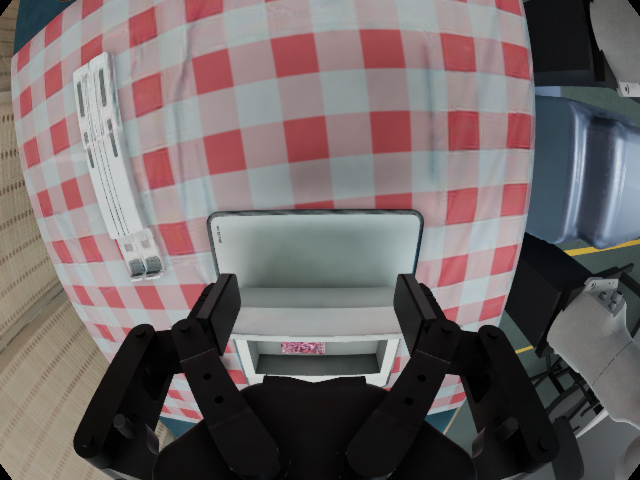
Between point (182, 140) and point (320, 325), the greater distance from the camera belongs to point (182, 140).
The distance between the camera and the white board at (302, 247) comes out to 28 cm.
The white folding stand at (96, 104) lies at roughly 19 cm from the camera.
